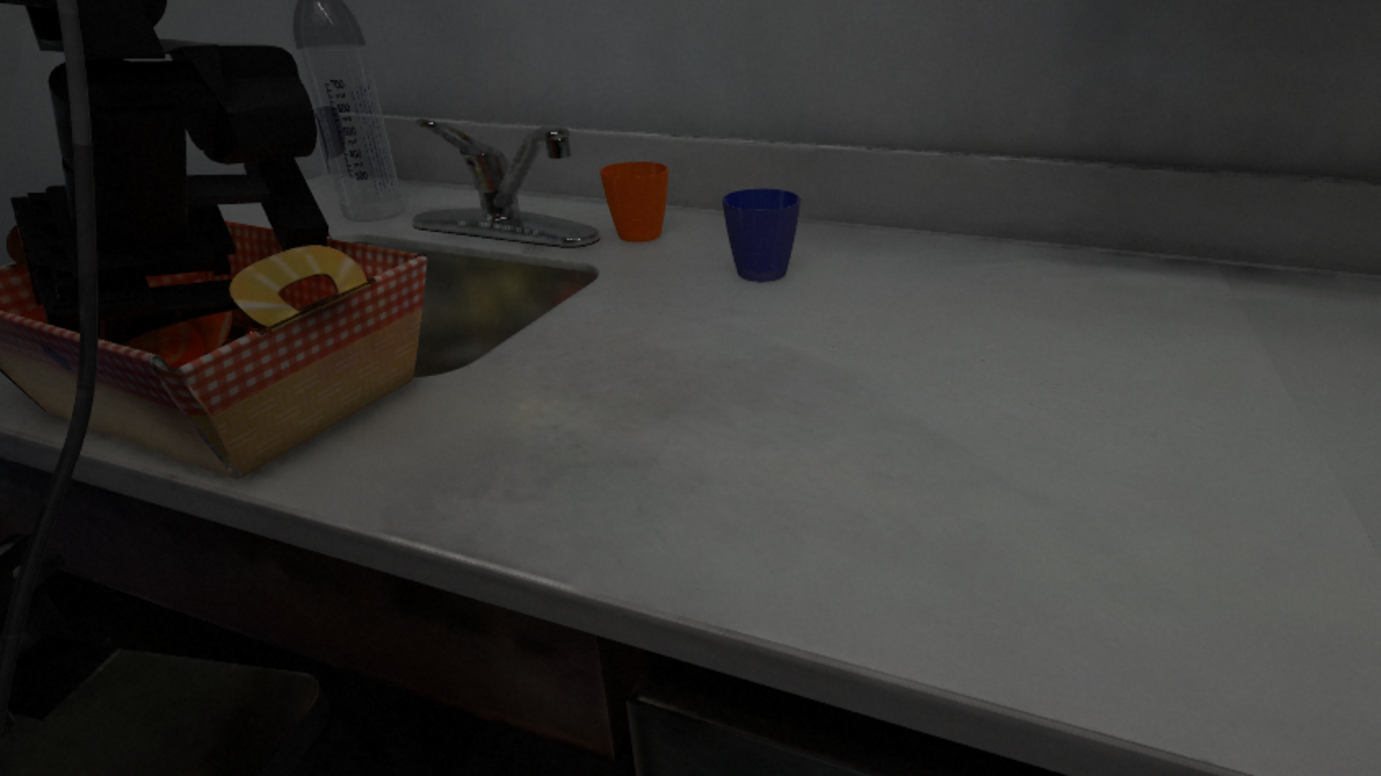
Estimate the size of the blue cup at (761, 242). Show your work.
Physical size ≈ 10.2 cm
Edge pixels: (761, 187), (761, 282)
Size in the image = 282 - 187 = 95 px
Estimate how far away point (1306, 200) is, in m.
0.733
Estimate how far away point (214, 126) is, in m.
0.440
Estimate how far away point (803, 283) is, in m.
0.737
